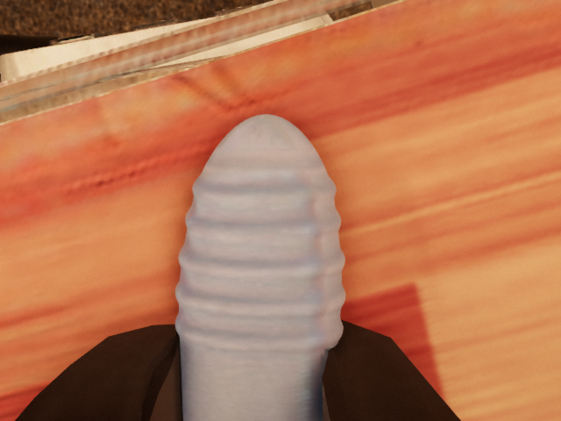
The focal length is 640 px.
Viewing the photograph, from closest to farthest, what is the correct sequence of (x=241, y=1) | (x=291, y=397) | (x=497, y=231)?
(x=291, y=397)
(x=497, y=231)
(x=241, y=1)

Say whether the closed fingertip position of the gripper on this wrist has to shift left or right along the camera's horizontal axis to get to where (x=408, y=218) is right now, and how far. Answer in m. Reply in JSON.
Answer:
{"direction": "right", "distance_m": 0.026}

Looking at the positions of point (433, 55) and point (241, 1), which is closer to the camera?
point (433, 55)

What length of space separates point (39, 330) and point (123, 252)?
2.2 centimetres

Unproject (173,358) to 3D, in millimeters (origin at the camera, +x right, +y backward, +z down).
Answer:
(-15, -90, 21)

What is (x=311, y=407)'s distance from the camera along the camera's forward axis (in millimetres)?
91

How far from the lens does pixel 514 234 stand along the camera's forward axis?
0.363 ft

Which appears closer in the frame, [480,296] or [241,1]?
[480,296]

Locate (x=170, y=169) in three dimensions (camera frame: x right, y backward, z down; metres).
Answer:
(-0.018, -0.108, -0.007)

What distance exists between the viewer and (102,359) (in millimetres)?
87

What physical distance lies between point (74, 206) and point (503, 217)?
73 mm

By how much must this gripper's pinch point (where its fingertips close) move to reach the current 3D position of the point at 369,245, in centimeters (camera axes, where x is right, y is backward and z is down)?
(1.9, -0.6, -2.3)

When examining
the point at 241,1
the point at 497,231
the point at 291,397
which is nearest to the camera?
the point at 291,397

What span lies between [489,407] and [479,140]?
5.0cm

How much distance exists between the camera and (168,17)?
60.4cm

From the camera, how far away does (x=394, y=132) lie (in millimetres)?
106

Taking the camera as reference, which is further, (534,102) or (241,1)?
(241,1)

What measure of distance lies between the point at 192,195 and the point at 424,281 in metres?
0.043

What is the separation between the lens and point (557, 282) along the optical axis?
4.44 inches

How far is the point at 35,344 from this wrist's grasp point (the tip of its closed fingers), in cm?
4.1

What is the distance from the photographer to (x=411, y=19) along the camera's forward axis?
0.333 feet

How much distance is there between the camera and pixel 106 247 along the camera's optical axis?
111 millimetres

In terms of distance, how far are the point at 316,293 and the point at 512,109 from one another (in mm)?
46

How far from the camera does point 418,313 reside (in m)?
0.114

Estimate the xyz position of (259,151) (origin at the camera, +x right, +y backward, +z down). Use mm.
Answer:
(-3, -92, -8)
